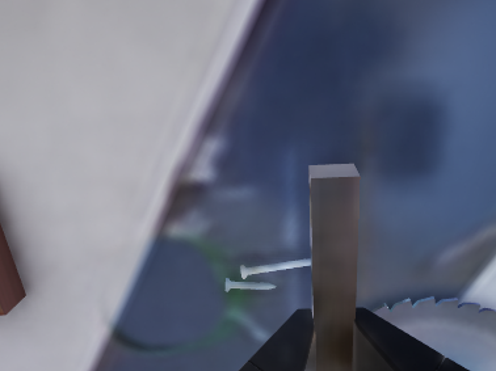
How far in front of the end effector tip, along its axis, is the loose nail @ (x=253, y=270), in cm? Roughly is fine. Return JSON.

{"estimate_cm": 5}

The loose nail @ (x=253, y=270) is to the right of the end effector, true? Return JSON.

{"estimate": false}

